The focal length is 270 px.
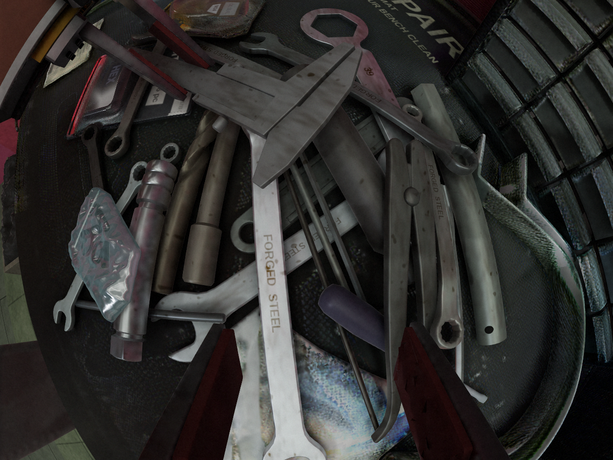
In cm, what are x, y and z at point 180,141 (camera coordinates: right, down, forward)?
(-8.6, -6.1, 16.4)

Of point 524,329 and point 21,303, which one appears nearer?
point 524,329

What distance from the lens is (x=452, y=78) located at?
0.590 ft

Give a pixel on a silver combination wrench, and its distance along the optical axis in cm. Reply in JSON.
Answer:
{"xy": [282, 356], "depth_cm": 12.7}

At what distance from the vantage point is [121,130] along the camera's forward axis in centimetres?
15.4

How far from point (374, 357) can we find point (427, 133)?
13.7 cm

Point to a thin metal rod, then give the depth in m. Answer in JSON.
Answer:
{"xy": [339, 275], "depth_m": 0.138}

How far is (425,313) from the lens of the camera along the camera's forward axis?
4.67 inches

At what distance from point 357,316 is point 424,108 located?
0.474ft

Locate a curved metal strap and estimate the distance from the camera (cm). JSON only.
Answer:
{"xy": [550, 242], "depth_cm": 13.8}

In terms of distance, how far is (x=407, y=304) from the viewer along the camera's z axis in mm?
150

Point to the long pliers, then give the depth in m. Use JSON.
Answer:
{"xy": [415, 193], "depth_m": 0.120}

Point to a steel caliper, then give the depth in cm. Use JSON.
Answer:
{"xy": [330, 80], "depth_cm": 10.3}

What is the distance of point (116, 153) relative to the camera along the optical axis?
14.9 centimetres

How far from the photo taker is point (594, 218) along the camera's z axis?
110 mm

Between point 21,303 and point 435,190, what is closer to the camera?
point 435,190

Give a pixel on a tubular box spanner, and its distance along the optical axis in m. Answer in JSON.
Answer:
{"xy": [466, 224], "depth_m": 0.145}

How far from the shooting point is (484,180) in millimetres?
147

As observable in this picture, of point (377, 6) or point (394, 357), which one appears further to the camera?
point (377, 6)

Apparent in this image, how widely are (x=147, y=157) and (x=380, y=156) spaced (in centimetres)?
15.7

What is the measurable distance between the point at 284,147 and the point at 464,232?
4.72 inches

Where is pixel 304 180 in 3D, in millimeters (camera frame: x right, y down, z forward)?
(-1, -29, 157)

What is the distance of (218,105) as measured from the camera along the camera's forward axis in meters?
0.12
